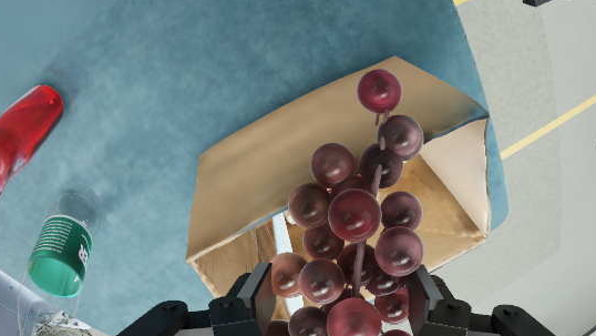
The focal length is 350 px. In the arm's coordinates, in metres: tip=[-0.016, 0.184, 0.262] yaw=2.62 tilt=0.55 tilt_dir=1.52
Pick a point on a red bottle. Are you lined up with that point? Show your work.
Red bottle: at (7, 145)
Going straight down, the gripper lands at: (276, 89)
Offset right in the picture ≈ -0.228 m
Offset up in the picture ≈ 0.043 m, after correcting for the viewing angle (in raw pixels, the point is below the landing spot)
Picture right, in the arm's axes = (cos(yaw), sin(yaw)) = (cos(2.62), sin(2.62)) = (-0.867, 0.498)
Picture up, in the arm's axes = (-sin(yaw), cos(yaw)) = (-0.498, -0.867)
Move = offset right × picture right + offset up × picture up = -0.228 × (-0.867, 0.498) + 0.043 × (-0.498, -0.867) = (0.176, -0.151) m
New position = tip + move = (-0.016, 0.184) + (0.176, -0.151) = (0.160, 0.033) m
Distance to move = √(0.176² + (-0.151)²) = 0.232 m
Lined up (within 0.02 m)? 0.232 ≥ 0.02, so no
